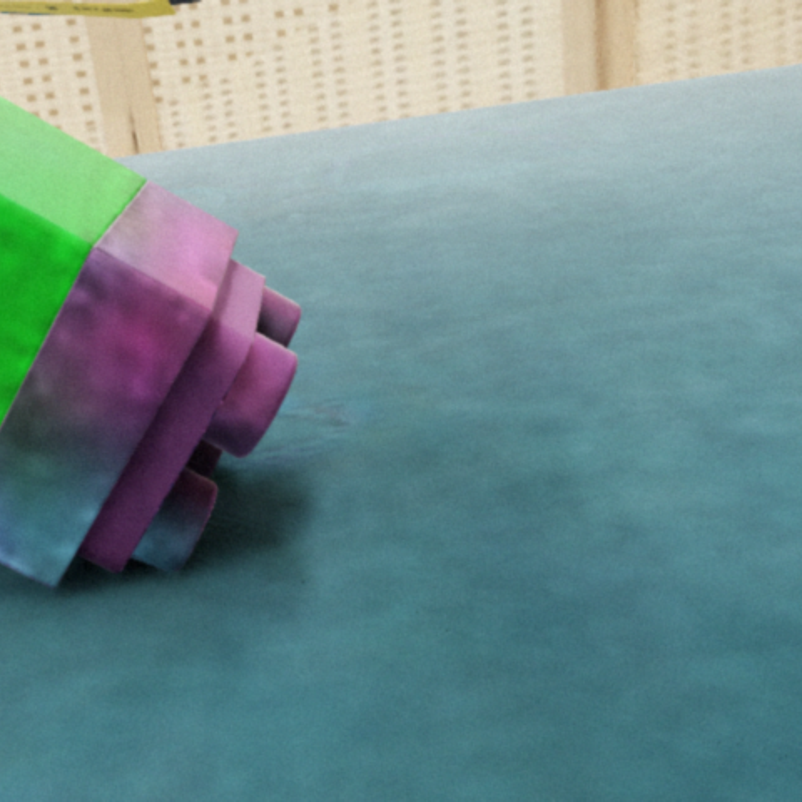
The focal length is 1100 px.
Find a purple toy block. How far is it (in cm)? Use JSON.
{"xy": [137, 350], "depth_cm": 18.2}
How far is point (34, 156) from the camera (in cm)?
20.2
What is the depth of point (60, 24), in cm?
124.3
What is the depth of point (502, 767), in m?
0.14
